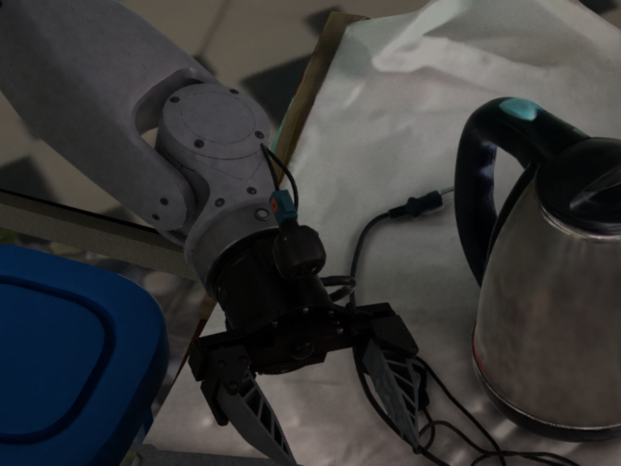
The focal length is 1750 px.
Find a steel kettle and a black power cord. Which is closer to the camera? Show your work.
Steel kettle: pixel (546, 298), depth ≈ 130.7 cm
Black power cord: pixel (431, 205), depth ≈ 156.0 cm
Comparison: 130.7 < 156.0
Closer: steel kettle
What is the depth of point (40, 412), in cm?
178.6
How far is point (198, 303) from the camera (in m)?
2.364
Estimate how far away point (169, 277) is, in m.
2.397
